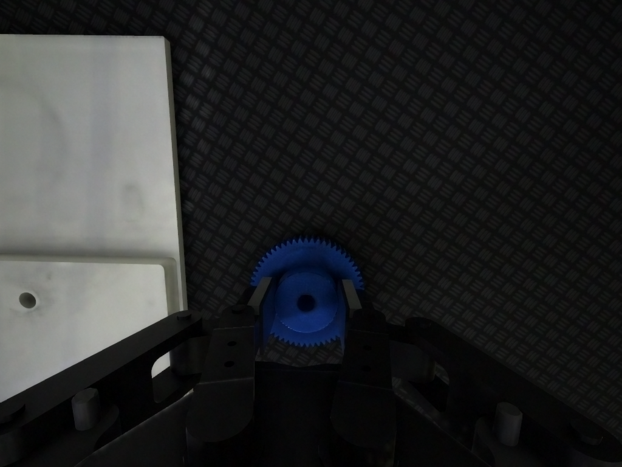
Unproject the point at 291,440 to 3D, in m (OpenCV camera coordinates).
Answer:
(-0.004, 0.041, 0.059)

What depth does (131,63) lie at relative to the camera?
14.6 centimetres

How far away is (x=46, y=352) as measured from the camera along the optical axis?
0.538ft

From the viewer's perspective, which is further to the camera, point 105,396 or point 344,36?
point 344,36

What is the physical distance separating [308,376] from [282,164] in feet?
0.372

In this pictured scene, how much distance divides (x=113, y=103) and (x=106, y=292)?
0.098m

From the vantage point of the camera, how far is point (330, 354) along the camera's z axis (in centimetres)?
18.2

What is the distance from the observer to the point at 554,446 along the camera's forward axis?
0.060m

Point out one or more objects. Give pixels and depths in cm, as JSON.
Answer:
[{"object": "large blue gear", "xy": [309, 274], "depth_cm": 14.5}]

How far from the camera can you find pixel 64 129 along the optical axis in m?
0.153

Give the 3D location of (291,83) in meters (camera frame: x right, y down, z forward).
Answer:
(-0.010, -0.078, 0.152)

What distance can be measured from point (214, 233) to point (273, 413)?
0.396 feet

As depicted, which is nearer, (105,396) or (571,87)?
(105,396)

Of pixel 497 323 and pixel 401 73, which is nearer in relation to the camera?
pixel 401 73

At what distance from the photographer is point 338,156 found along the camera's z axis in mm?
159

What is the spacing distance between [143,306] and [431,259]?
0.162 m

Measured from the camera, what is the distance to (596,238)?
0.540 feet

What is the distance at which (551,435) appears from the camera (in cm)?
6.1
